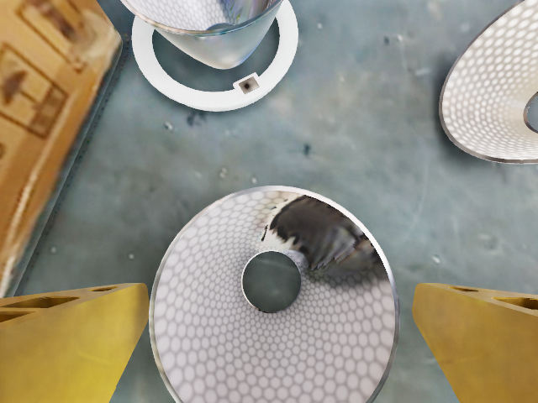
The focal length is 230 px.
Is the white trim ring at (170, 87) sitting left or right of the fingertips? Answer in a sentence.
To center on the white trim ring at (170, 87), the arm must translate left.
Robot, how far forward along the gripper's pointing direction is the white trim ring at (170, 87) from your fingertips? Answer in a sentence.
The gripper's remaining advance to be level with the white trim ring at (170, 87) is 5.7 centimeters.
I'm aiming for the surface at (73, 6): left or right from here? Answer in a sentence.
Aligning the TCP with the surface at (73, 6) requires a shift to the left.
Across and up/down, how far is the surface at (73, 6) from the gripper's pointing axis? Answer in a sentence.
The alignment correction needed for the surface at (73, 6) in gripper coordinates is 8.7 centimeters left and 11.1 centimeters up.
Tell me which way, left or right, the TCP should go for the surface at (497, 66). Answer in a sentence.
To bring the tool in line with the surface at (497, 66), nudge it right.
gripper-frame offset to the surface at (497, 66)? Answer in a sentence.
The hand-frame displacement from the fingertips to the surface at (497, 66) is 11.7 centimeters right, 9.4 centimeters up and 6.4 centimeters forward.
